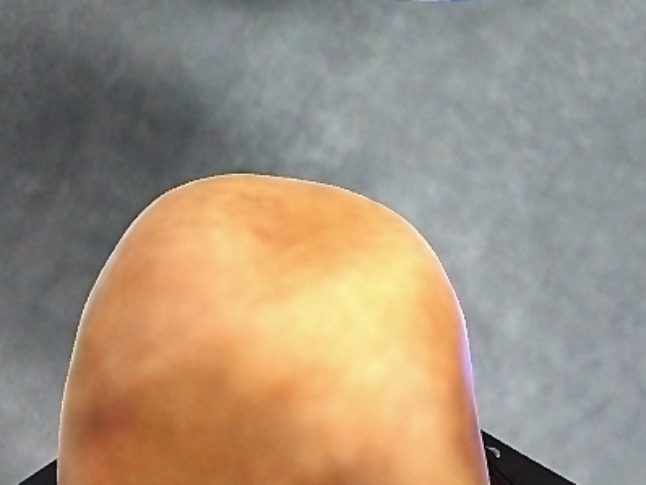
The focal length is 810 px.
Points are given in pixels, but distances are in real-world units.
Q: How far does point (98, 453) sit from point (312, 393)?
A: About 0.026m.
Q: What depth would a depth sensor at the camera report for point (343, 80)?
A: About 0.232m.
Q: Point (98, 453) is how far from the camera?
A: About 0.089m.
Q: How far from the camera would you say point (231, 166) is?
A: About 0.228m.
Q: Where along the depth axis is point (599, 143), counting from the camera?
A: About 0.235m.
Q: What is the depth value of point (494, 326)?
A: About 0.230m.
